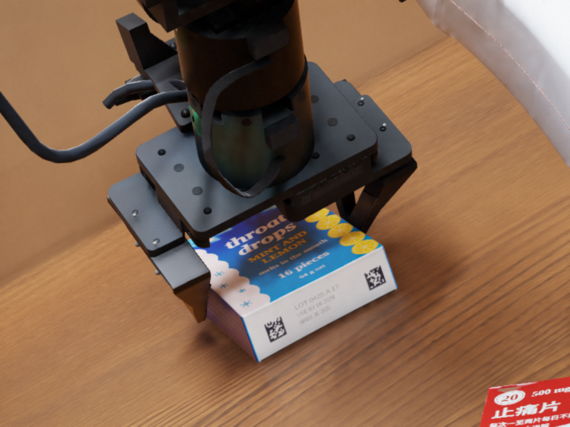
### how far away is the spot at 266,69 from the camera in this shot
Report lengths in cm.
101.6

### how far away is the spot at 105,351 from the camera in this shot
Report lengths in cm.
118.8

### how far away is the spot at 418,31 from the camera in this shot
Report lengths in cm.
141.5

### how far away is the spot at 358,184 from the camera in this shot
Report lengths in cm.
110.4

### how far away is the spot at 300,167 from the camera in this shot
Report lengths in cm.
108.1

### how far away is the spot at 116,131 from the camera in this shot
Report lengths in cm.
101.3

